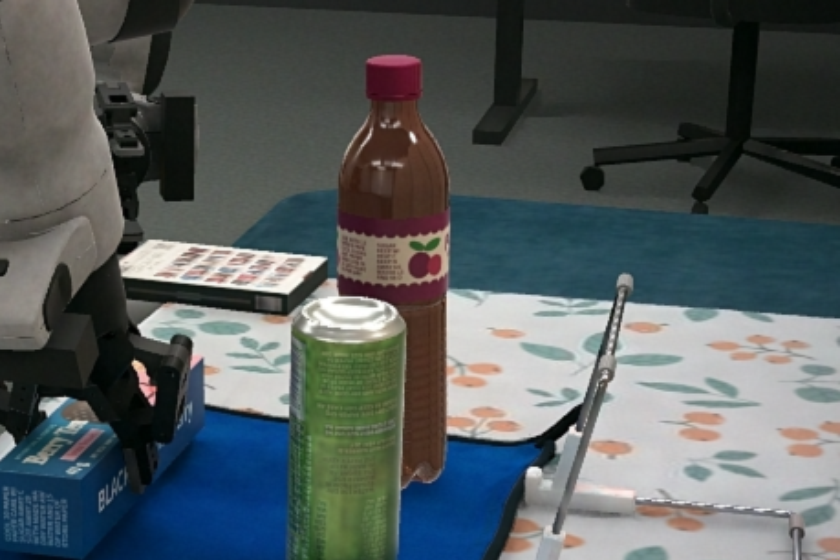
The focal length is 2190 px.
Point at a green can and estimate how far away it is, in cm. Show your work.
Location: (361, 544)
Edges: (289, 447), (402, 451)
Apparent size = sqrt((402 - 289)^2 + (451 - 447)^2) = 113 px
Actual size: about 5.6 cm
Distance from the camera = focal length * actual size / apparent size = 2190 * 5.6 / 113 = 108.5 cm
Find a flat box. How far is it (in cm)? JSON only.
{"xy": [255, 286], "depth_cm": 157.1}
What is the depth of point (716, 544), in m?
1.183
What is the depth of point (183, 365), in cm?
111.6
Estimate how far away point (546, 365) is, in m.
1.460
